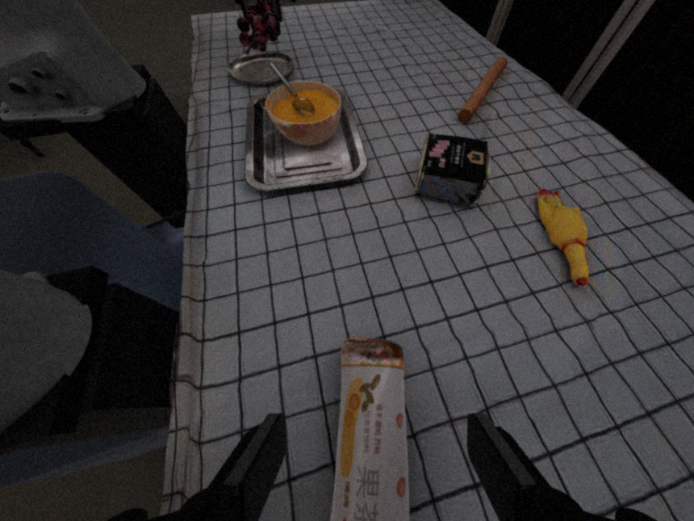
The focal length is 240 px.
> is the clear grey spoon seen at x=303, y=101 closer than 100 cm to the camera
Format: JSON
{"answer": true}
